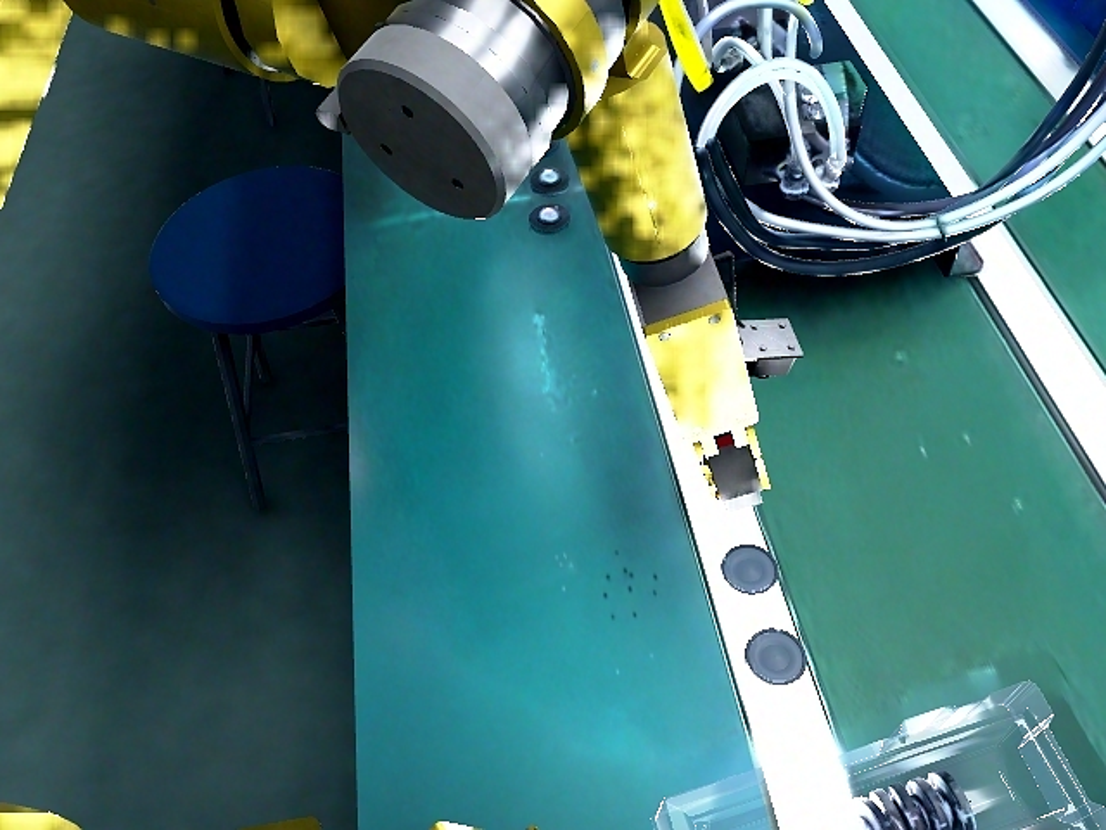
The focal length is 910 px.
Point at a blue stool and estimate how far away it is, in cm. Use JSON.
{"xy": [223, 260], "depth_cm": 122.7}
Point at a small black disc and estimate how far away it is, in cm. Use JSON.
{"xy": [548, 178], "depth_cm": 81.1}
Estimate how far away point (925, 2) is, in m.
0.969
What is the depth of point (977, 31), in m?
0.931
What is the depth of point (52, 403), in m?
1.688
